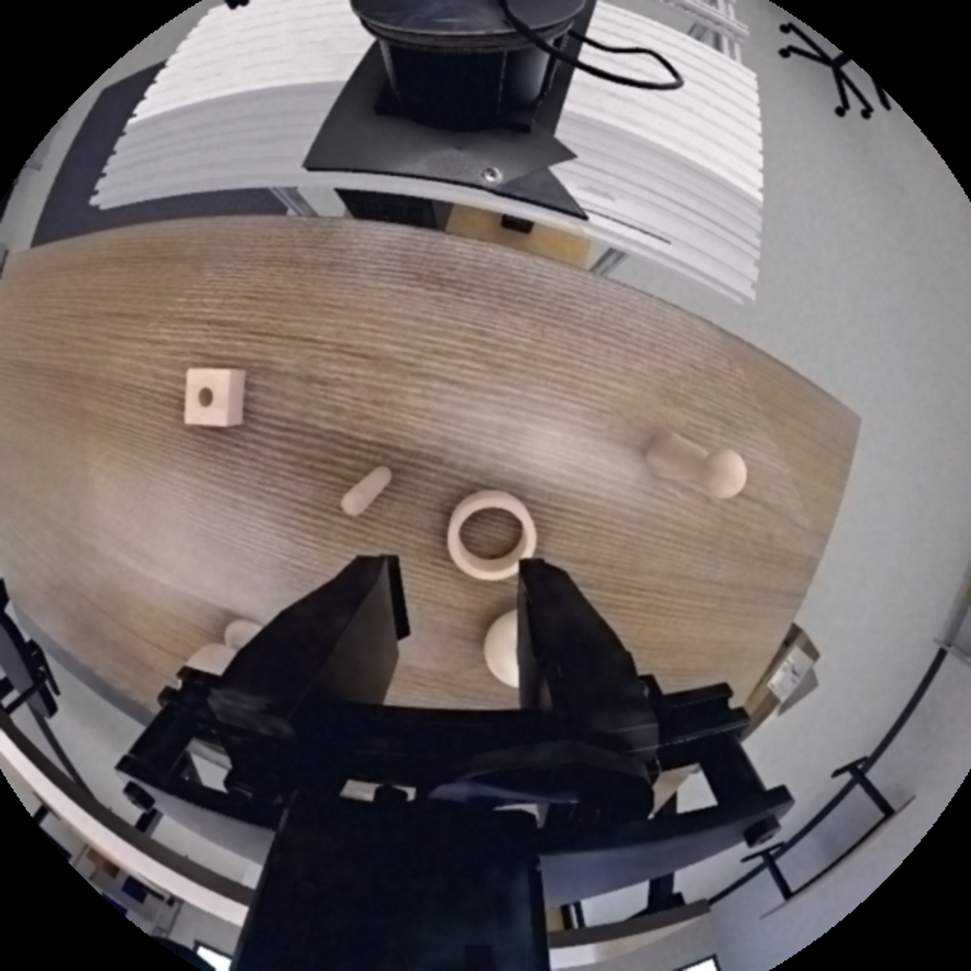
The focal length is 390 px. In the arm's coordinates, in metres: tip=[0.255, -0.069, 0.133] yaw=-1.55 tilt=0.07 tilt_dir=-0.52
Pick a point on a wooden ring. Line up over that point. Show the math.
Wooden ring: pixel (498, 498)
Going straight down, the gripper lands at: (463, 508)
Gap right in the picture ≈ 0.016 m
Gap up in the picture ≈ 0.005 m
Picture right, in the arm's axes = (cos(yaw), sin(yaw)) = (cos(-1.55), sin(-1.55)) = (0.021, -1.000)
Picture up, in the arm's axes = (-sin(yaw), cos(yaw)) = (1.000, 0.021)
Move = gap right × picture right + gap up × picture up = 0.016 × (0.021, -1.000) + 0.005 × (1.000, 0.021) = (0.005, -0.016) m
Target = tip + move = (0.255, -0.069) + (0.005, -0.016) = (0.260, -0.085) m
Length of the move = √(0.005² + (-0.016)²) = 0.017 m
Lined up to begin with (within 0.02 m)? 0.017 < 0.02, so yes
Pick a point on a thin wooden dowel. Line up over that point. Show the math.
Thin wooden dowel: pixel (361, 501)
Going straight down, the gripper lands at: (463, 508)
Gap right in the picture ≈ -0.035 m
Gap up in the picture ≈ 0.013 m
Picture right, in the arm's axes = (cos(yaw), sin(yaw)) = (cos(-1.55), sin(-1.55)) = (0.021, -1.000)
Picture up, in the arm's axes = (-sin(yaw), cos(yaw)) = (1.000, 0.021)
Move = gap right × picture right + gap up × picture up = -0.035 × (0.021, -1.000) + 0.013 × (1.000, 0.021) = (0.012, 0.035) m
Target = tip + move = (0.255, -0.069) + (0.012, 0.035) = (0.267, -0.034) m
Length of the move = √(0.012² + 0.035²) = 0.037 m
Lined up to begin with (within 0.02 m)? 0.037 ≥ 0.02, so no
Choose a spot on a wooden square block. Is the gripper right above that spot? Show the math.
Wooden square block: pixel (207, 396)
Going straight down, the gripper lands at: (463, 508)
Gap right in the picture ≈ -0.134 m
Gap up in the picture ≈ 0.057 m
Picture right, in the arm's axes = (cos(yaw), sin(yaw)) = (cos(-1.55), sin(-1.55)) = (0.021, -1.000)
Picture up, in the arm's axes = (-sin(yaw), cos(yaw)) = (1.000, 0.021)
Move = gap right × picture right + gap up × picture up = -0.134 × (0.021, -1.000) + 0.057 × (1.000, 0.021) = (0.054, 0.135) m
Target = tip + move = (0.255, -0.069) + (0.054, 0.135) = (0.309, 0.066) m
Length of the move = √(0.054² + 0.135²) = 0.145 m
Lined up (within 0.02 m)? 0.145 ≥ 0.02, so no
